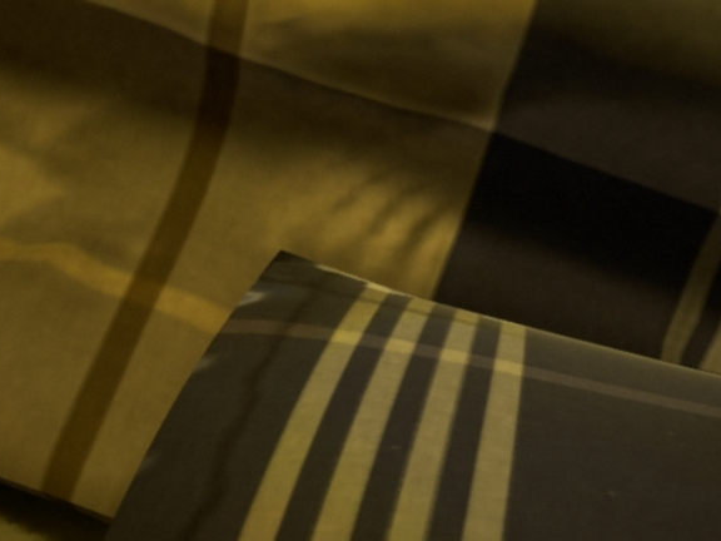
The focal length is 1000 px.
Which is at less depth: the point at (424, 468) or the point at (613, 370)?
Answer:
point at (424, 468)
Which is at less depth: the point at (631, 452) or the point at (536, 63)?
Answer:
point at (631, 452)
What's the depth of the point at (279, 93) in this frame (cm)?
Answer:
26.1
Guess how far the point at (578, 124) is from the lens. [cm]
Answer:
24.9
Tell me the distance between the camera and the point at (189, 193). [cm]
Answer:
27.1
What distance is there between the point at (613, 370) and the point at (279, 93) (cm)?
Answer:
11.0
